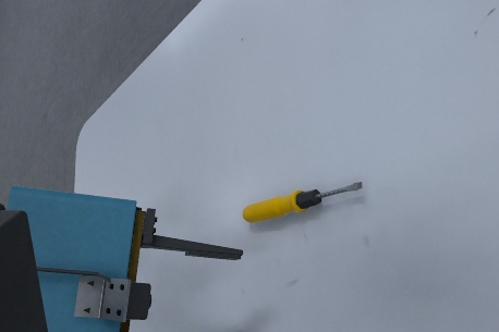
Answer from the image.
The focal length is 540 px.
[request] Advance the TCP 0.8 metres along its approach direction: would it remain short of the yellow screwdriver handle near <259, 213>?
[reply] No
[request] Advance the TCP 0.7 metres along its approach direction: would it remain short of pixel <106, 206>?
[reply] No
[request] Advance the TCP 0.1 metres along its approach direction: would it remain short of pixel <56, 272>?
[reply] Yes
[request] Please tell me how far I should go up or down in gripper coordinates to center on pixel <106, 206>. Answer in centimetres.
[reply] Down by 9.3 centimetres
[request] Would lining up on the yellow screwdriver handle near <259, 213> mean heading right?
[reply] No
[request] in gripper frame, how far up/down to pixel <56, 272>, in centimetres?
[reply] Down by 12.7 centimetres
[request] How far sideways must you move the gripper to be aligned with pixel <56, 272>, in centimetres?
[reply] Left by 15.8 centimetres
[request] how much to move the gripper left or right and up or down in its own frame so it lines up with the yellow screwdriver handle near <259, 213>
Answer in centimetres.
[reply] Left by 3.0 centimetres, down by 13.2 centimetres
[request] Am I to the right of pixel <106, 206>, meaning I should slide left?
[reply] Yes
